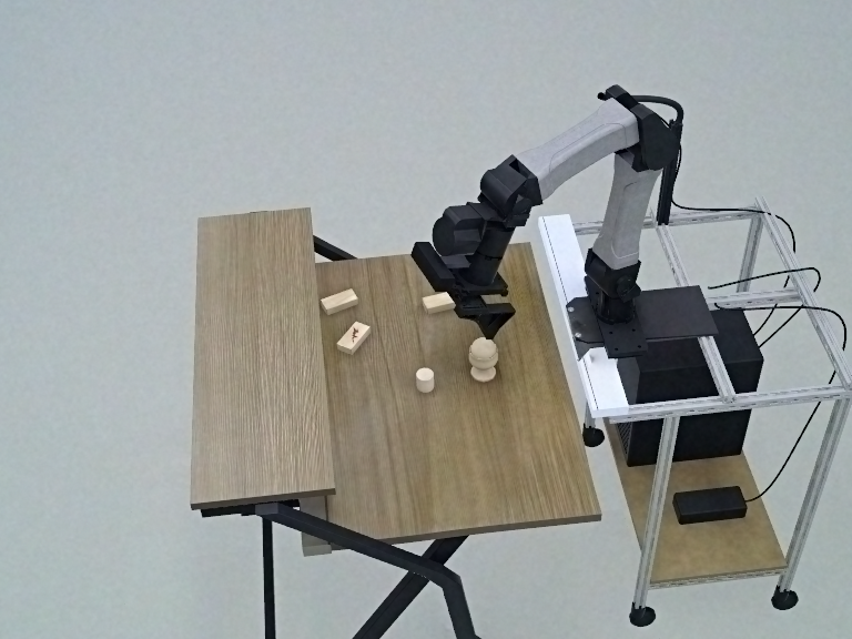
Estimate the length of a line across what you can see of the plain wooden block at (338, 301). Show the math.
Real span ≈ 6.4 cm
Endpoints: (322, 307), (356, 295)
Span in the image = √((356 − 322)² + (307 − 295)²) = 36 px
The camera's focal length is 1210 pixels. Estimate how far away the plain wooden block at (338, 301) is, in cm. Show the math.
Depth = focal length × real span / span in the image = 1210 × 6.4 / 36 = 215.1 cm
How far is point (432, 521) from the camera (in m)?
1.825
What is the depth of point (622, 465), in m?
2.582
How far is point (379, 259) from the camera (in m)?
2.251
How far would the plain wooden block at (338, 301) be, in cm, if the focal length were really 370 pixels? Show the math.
Depth = focal length × real span / span in the image = 370 × 6.4 / 36 = 65.8 cm
